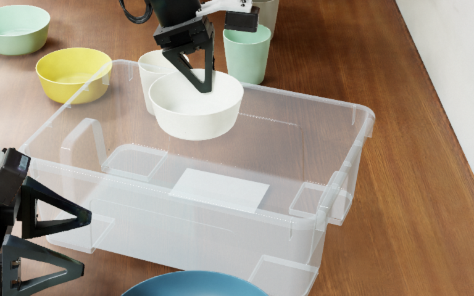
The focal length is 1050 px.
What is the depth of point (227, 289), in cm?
121.6
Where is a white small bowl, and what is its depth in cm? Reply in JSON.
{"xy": [167, 99], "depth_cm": 134.9}
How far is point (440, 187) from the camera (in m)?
1.45
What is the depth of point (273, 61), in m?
1.75
